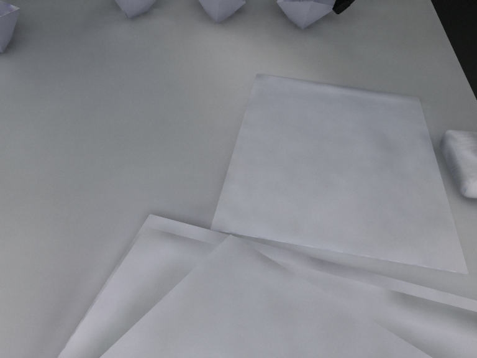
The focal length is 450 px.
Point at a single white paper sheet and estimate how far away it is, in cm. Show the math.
Location: (343, 165)
Edge pixels: (234, 149), (444, 186)
Span in the image = sqrt((444 - 234)**2 + (186 - 149)**2) = 213 px
True span ~ 21.8 cm
Depth = focal length * true span / span in the image = 450 * 21.8 / 213 = 46.1 cm
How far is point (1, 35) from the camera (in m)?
0.595
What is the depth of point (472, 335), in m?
0.325
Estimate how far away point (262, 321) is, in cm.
32.3
